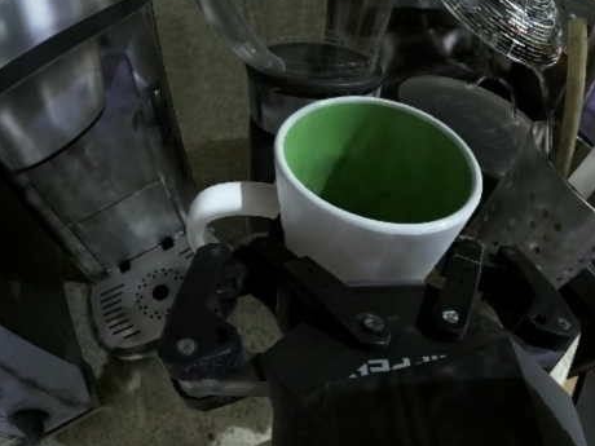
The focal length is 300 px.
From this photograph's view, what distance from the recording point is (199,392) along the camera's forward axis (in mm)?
72

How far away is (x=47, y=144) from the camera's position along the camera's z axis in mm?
90

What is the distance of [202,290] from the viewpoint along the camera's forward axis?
9.1 centimetres

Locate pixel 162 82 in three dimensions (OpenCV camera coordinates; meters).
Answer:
(-0.103, -0.107, 0.194)

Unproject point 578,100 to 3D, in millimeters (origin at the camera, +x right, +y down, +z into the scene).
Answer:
(234, -106, 155)

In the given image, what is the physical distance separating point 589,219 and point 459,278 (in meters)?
0.147

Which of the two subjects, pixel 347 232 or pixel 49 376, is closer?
pixel 347 232

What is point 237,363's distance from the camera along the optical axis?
0.073m

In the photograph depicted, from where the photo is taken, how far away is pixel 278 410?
0.199ft

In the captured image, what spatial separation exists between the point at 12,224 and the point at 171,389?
21.6 centimetres

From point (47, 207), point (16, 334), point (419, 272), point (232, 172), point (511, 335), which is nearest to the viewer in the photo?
point (511, 335)

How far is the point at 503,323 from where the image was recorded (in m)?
0.105

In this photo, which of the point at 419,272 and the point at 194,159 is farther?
the point at 194,159

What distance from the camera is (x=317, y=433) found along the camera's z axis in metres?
0.041

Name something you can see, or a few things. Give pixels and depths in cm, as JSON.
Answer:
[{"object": "white mug", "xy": [367, 181], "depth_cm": 17.2}, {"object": "coffee maker drip tray", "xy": [161, 260], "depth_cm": 28.1}, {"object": "flat grey utensil", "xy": [585, 176], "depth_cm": 17.4}, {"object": "wooden spoon", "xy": [569, 110], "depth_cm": 17.0}]

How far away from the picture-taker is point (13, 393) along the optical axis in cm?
10.6

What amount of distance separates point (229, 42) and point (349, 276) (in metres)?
0.157

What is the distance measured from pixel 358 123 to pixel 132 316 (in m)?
0.252
